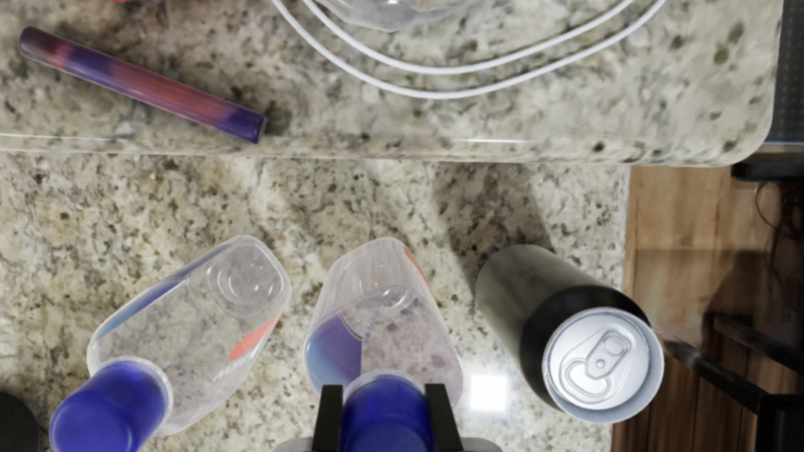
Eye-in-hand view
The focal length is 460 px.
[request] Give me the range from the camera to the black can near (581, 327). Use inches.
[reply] 8.2 inches
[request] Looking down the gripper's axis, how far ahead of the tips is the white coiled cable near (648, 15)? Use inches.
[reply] 1.9 inches
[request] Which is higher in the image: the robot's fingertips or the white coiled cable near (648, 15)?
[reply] the white coiled cable near (648, 15)
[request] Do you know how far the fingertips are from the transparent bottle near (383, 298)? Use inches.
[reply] 1.7 inches
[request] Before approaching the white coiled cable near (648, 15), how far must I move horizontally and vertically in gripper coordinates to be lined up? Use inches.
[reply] 4.5 inches right and 5.9 inches up
